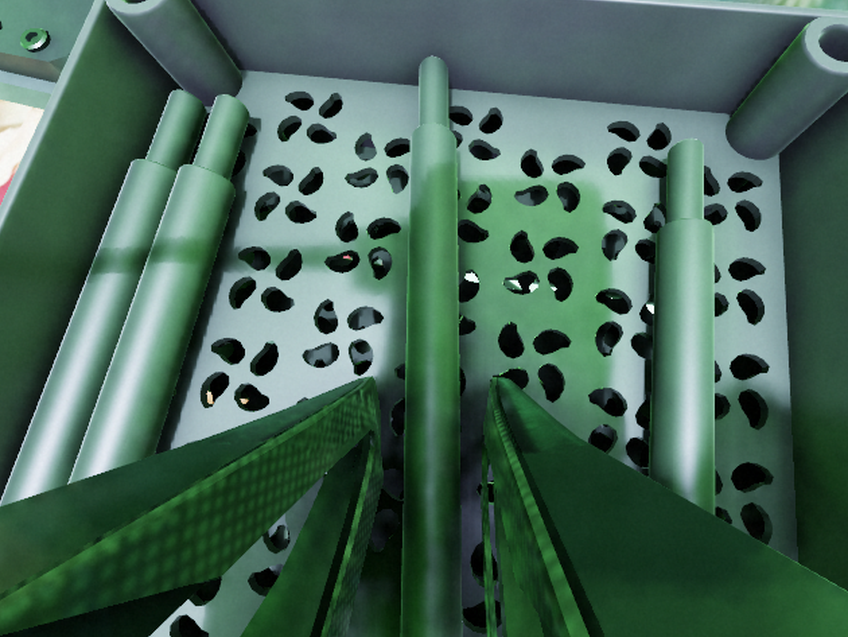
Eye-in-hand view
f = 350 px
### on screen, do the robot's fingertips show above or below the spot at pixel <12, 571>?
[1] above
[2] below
1

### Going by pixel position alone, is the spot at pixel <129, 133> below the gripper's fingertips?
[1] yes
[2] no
2

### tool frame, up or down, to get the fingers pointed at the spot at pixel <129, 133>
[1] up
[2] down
1

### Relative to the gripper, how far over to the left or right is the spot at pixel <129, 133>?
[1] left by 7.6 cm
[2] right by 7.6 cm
1

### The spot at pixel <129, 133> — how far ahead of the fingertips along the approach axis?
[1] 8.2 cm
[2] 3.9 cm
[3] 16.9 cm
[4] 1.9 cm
2

